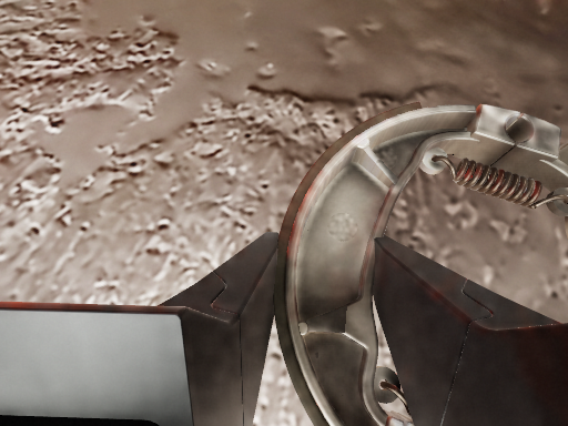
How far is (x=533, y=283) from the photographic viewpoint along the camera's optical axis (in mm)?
184

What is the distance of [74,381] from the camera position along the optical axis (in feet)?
0.126

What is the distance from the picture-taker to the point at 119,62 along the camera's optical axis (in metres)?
0.227

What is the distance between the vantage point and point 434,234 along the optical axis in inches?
7.58

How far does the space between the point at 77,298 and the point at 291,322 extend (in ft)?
0.455

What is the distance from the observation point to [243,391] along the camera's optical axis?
2.60 inches

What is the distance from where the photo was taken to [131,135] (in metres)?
0.210

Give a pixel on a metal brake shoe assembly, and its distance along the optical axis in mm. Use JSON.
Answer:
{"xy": [344, 247], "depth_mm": 106}

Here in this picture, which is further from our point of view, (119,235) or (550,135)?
(119,235)

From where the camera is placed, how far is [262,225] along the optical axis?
0.193m

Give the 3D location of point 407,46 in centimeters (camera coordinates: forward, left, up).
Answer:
(23.5, -8.1, 10.9)

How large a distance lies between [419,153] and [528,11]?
0.711ft

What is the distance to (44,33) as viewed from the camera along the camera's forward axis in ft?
0.765

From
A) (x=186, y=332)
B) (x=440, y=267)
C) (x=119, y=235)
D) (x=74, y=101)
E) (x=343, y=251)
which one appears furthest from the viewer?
(x=74, y=101)

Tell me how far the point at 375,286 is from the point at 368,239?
1.4 centimetres

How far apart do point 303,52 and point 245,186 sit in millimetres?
101

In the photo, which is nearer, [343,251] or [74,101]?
[343,251]

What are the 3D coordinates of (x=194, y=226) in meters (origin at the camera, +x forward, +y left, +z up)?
(0.192, 0.048, -0.007)
